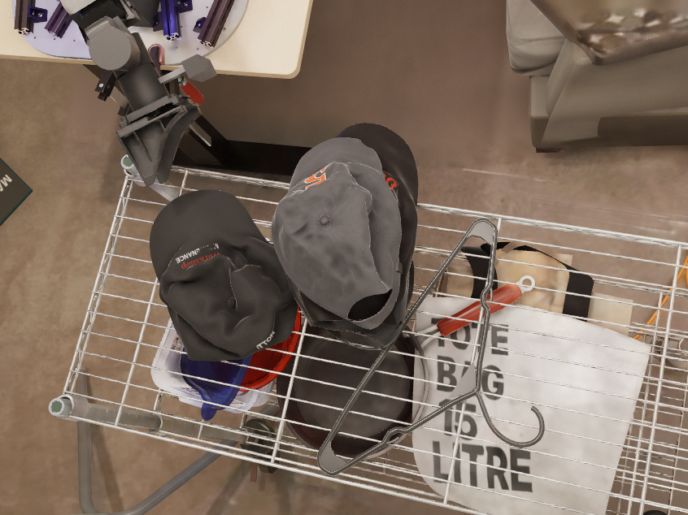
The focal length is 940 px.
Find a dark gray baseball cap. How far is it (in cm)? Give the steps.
Position in the image: (339, 198)
Edge pixels: (313, 301), (380, 163)
Size in pixels = √((380 − 313)² + (301 − 163)²) = 153 px
True size ≈ 20.8 cm
Depth = focal length × true size / size in pixels = 940 × 20.8 / 153 = 127.8 cm
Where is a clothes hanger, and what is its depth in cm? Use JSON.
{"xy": [330, 466], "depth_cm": 124.9}
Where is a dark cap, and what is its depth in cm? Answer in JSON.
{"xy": [246, 293], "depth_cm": 128.2}
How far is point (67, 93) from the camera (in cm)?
266.7
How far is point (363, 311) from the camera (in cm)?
123.8
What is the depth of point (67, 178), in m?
2.594
